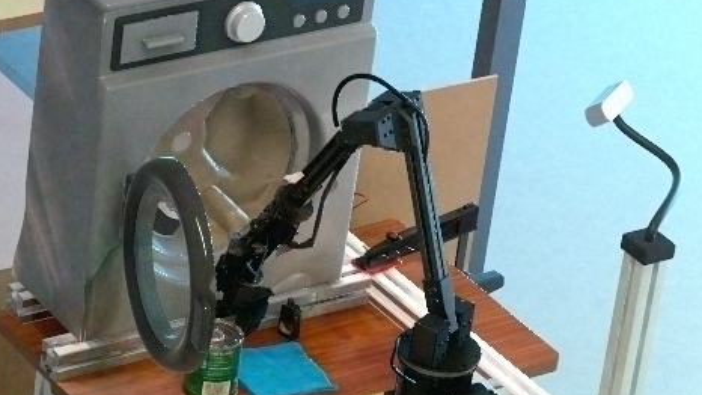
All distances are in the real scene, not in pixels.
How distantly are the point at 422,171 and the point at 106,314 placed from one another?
0.45 m

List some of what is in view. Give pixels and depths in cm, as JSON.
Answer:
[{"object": "white washing machine dial", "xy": [241, 21], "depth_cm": 429.9}, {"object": "washing machine door", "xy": [157, 302], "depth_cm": 429.2}, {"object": "grey washing machine soap drawer", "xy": [157, 30], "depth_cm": 425.1}, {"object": "small black bottle", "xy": [293, 312], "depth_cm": 452.4}, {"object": "blue folded cloth", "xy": [256, 371], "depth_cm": 446.0}]

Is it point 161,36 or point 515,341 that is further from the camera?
point 515,341

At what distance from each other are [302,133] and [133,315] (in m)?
0.34

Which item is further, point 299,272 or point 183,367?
point 299,272

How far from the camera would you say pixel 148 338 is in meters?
4.28

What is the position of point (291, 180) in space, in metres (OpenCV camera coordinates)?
(-0.069, -0.020, 4.327)

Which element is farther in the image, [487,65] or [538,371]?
[487,65]

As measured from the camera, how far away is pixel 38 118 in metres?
4.38

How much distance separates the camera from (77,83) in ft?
14.07

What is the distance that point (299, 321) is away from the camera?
4537mm

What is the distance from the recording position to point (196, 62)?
431.1cm

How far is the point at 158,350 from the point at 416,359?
296mm

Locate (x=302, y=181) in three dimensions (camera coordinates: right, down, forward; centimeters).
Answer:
(-5.7, -1.8, 430.4)

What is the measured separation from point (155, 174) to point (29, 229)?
1.018 feet

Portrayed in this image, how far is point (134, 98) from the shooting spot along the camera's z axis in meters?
4.27

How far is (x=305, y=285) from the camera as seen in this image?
180.07 inches

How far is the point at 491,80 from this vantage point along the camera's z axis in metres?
4.88
